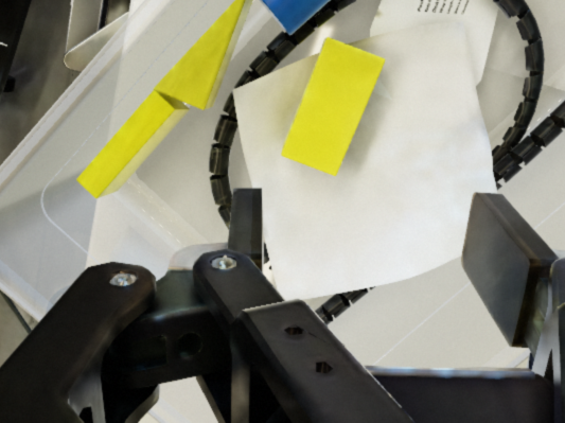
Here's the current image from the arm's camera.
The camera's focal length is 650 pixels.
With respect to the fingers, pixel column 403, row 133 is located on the right.
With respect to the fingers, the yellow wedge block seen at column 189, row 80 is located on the left.
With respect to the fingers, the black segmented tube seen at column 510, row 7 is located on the right.
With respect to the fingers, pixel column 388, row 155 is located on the right.
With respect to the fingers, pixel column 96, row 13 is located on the left.
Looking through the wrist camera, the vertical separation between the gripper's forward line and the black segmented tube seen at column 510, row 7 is three centimetres up.
